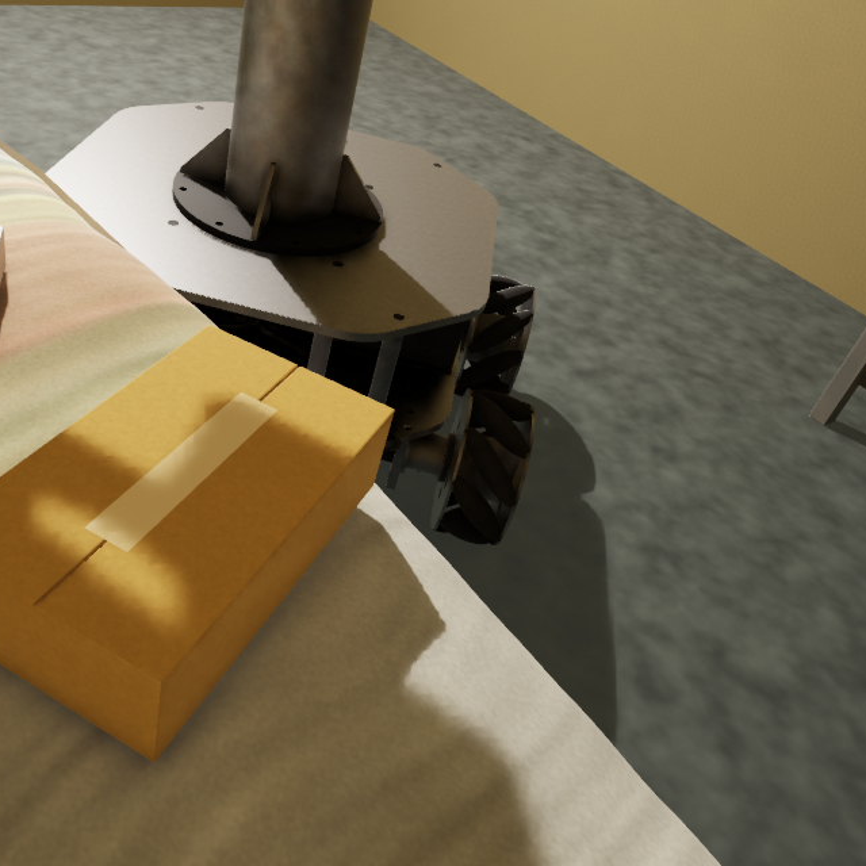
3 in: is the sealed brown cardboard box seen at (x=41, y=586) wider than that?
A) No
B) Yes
B
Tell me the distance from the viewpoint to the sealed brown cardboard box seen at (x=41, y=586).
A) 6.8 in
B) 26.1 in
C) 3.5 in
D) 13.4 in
D
